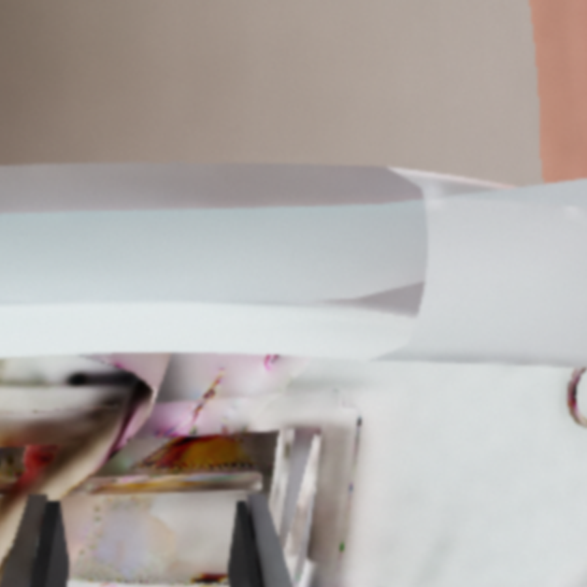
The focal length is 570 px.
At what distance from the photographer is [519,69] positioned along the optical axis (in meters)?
0.121

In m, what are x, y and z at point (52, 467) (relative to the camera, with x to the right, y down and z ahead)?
(-0.075, 0.054, 0.160)

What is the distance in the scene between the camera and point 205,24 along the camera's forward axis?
0.375ft

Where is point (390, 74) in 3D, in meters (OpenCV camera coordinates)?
(0.023, -0.049, 0.122)

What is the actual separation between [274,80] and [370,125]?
0.023 metres

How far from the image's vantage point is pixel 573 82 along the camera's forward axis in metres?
0.114

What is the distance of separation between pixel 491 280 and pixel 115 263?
0.017m

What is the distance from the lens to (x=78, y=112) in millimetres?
113

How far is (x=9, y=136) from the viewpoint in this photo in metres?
0.111

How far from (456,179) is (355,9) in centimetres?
11.9

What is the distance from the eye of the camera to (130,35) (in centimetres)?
11.2

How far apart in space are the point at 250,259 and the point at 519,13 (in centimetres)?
12.8

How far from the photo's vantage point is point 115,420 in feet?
0.522

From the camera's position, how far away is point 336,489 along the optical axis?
0.561 feet

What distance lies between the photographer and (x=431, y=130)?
0.123 meters

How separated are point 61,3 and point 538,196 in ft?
0.410

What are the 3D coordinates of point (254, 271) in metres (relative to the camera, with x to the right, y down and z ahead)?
(-0.002, -0.001, 0.031)
